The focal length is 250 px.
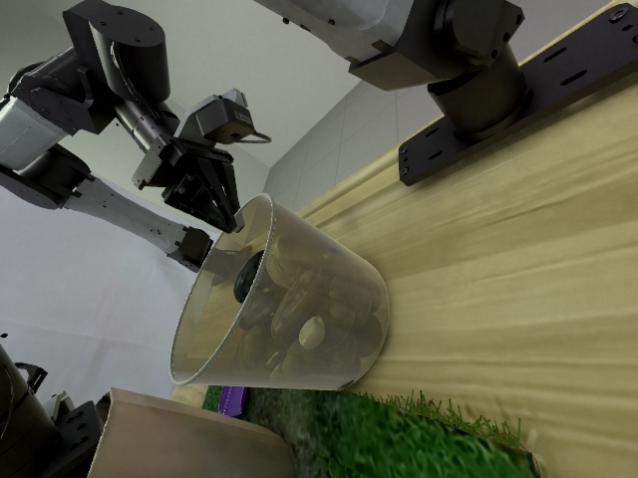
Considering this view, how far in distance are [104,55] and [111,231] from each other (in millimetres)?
619

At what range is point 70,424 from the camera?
22.1cm

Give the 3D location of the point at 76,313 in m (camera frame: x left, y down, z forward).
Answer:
(0.579, 0.177, 0.597)

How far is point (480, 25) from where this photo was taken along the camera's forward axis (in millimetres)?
157

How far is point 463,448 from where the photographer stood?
0.162 meters

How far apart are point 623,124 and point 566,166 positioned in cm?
3.9

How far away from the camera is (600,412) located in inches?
5.19

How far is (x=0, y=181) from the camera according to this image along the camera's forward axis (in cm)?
38.8

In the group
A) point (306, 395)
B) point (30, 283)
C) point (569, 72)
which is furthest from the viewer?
point (30, 283)

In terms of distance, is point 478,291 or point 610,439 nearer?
point 610,439

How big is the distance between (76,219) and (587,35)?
37.66 inches

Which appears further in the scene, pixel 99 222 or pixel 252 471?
pixel 99 222

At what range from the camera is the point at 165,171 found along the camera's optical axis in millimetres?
255

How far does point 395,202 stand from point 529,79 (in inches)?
6.51

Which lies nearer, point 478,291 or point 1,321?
point 478,291

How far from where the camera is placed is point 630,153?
169mm

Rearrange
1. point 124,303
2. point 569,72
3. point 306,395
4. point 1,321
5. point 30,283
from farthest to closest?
point 124,303 > point 30,283 > point 1,321 > point 306,395 > point 569,72

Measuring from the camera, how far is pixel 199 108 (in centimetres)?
24.3

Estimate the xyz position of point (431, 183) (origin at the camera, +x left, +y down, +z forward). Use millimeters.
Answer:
(-131, -65, 292)

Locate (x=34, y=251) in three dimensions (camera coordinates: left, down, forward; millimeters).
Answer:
(653, 29, 575)

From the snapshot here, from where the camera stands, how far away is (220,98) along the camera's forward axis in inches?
9.52

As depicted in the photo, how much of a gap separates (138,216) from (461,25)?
0.577 meters

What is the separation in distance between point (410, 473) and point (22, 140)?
56.9 cm
